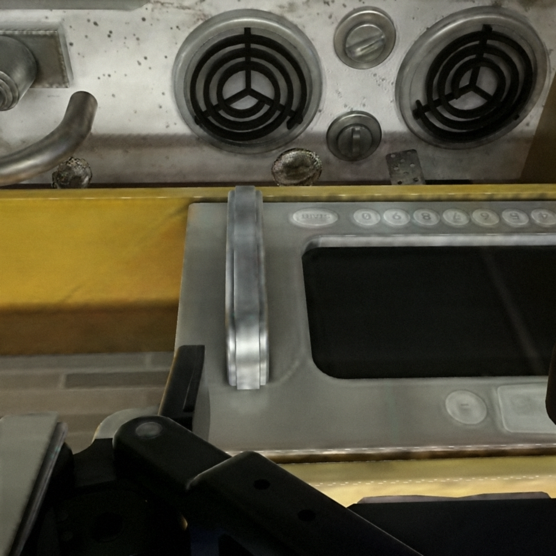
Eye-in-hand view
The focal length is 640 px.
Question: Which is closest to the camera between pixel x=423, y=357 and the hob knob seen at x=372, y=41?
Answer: Pixel x=423, y=357

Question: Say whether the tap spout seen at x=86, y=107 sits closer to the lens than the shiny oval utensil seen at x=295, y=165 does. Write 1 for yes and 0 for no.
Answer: 1

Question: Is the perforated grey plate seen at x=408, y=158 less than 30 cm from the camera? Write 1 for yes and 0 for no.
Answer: 0

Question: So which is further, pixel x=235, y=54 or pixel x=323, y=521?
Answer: Pixel x=235, y=54

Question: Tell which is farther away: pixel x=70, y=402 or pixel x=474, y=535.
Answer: Pixel x=70, y=402

